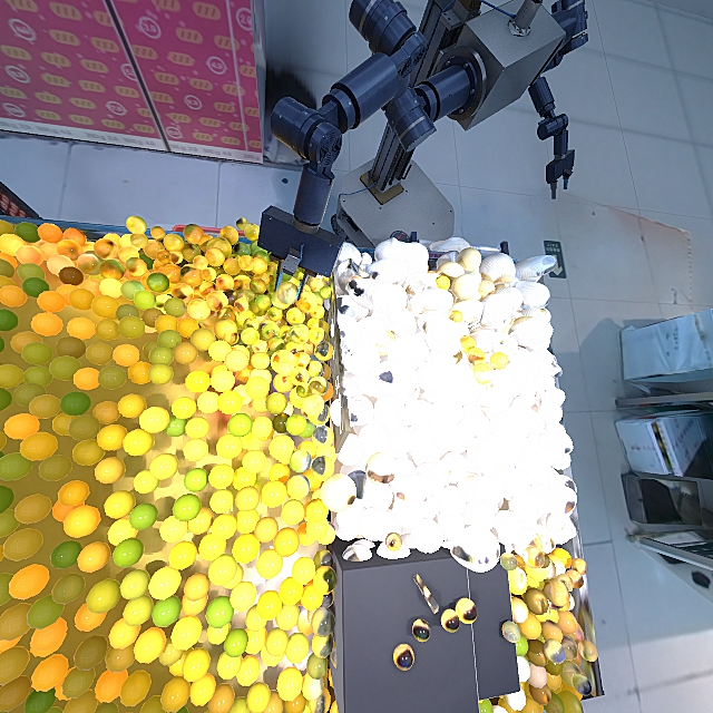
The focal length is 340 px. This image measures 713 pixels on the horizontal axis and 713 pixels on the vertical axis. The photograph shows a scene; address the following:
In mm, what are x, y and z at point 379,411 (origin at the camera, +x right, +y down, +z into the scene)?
(58, 140, 855)

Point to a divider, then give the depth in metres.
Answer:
[332, 311], 0.933 metres

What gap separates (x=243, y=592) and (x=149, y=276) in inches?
31.27

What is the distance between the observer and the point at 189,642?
69.6cm

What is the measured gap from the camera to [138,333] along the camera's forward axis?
0.82 m

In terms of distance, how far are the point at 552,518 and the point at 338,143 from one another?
1067 millimetres

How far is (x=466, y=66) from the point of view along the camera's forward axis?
922mm

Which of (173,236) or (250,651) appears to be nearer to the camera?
(250,651)

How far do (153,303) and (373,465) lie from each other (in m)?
0.69

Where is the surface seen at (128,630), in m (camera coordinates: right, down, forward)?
(-0.457, 0.549, 0.677)

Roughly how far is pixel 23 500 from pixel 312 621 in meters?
0.64

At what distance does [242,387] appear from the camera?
0.86 meters

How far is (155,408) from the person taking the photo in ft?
2.41

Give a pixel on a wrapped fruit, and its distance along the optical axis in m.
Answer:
(440, 373), 0.822 m

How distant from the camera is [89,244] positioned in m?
0.96

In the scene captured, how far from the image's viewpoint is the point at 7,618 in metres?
0.63

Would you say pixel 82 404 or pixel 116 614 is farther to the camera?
pixel 116 614

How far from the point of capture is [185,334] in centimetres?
84.2
